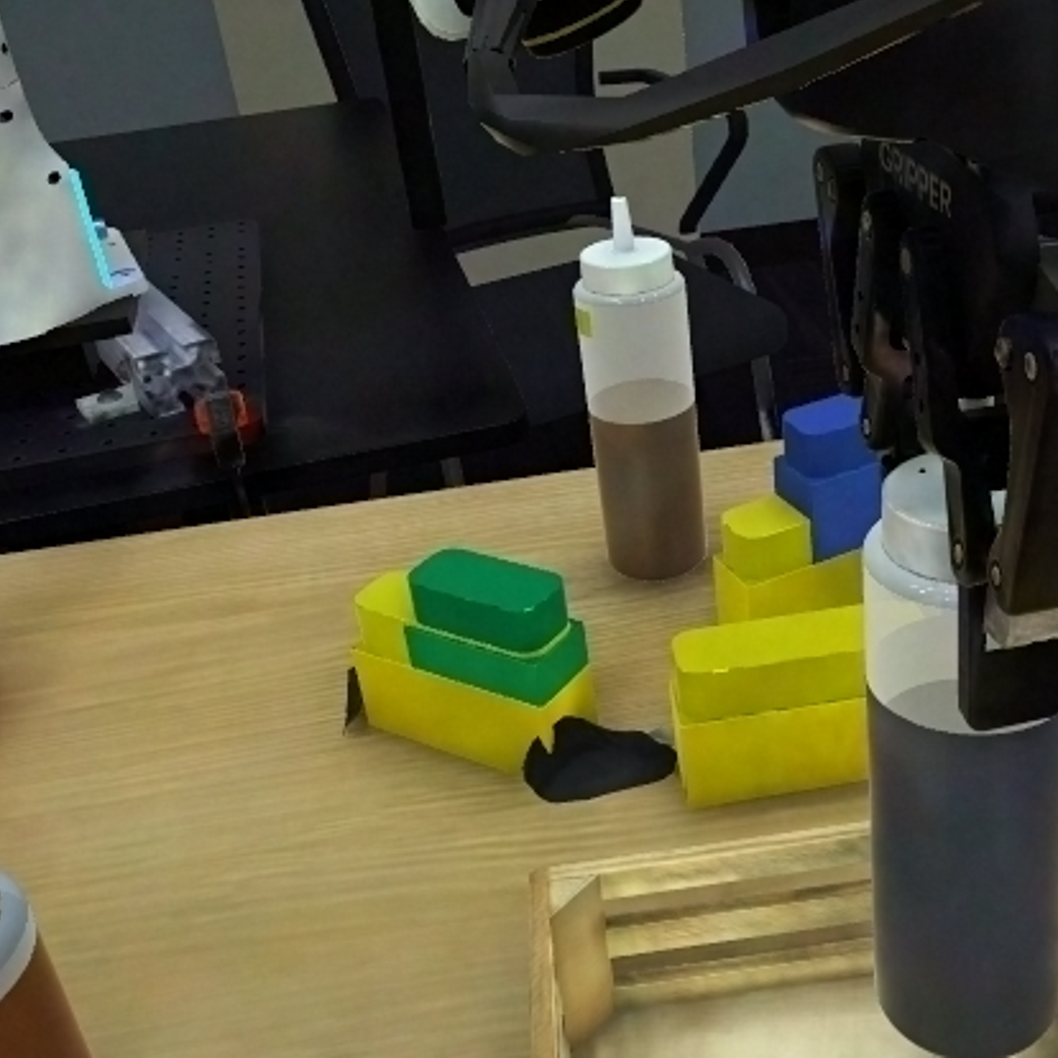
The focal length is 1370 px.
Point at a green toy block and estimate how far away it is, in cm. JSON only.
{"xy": [474, 578], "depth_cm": 50.3}
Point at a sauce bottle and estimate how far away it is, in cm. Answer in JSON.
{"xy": [645, 389], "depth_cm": 58.8}
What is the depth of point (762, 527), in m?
0.559
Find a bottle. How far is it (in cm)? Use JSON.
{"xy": [959, 949], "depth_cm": 32.6}
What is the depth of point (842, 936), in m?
0.440
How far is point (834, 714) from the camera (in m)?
0.488
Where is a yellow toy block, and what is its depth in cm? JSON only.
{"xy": [479, 727], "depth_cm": 52.0}
